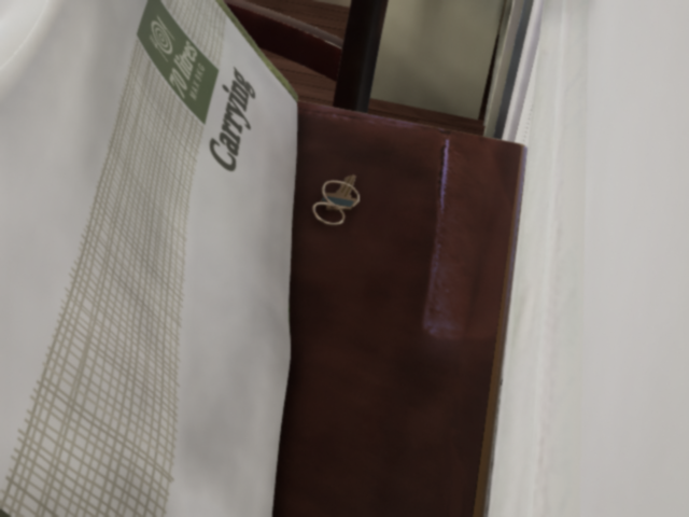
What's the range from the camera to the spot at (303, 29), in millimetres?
1289 mm
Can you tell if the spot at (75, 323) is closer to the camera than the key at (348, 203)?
Yes
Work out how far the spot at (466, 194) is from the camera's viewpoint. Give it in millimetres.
770 mm
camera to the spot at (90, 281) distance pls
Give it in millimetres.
440 mm
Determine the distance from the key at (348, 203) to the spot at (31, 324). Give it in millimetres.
373 mm
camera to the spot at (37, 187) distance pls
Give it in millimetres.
429 mm
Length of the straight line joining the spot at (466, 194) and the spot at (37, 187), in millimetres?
402 mm
